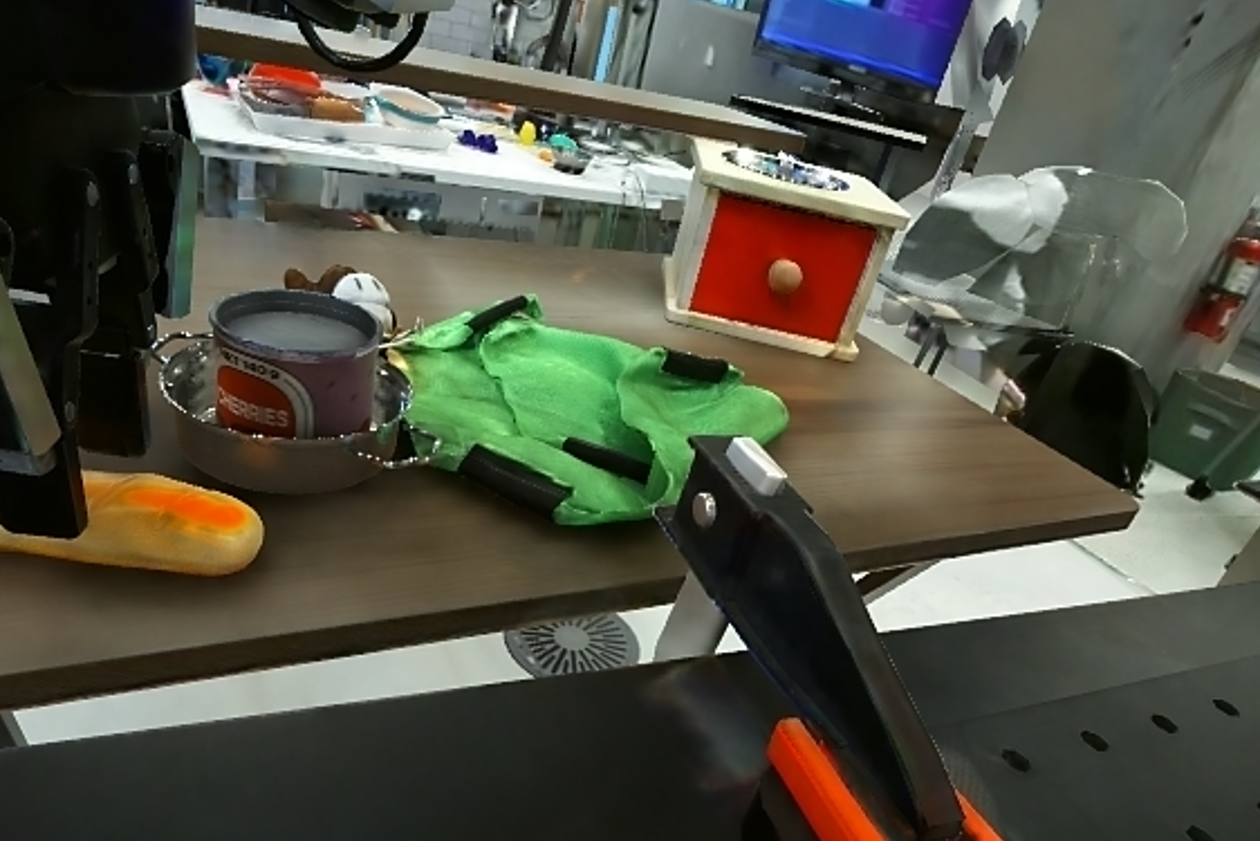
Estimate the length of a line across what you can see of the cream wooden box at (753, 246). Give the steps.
True span ~ 16.2 cm
Opposite edges: (679, 229), (877, 275)
Span in pixels = sqrt((877 - 679)**2 + (275 - 229)**2) = 203 px
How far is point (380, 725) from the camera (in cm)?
16.1
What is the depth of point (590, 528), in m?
0.358
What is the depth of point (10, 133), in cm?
18.5
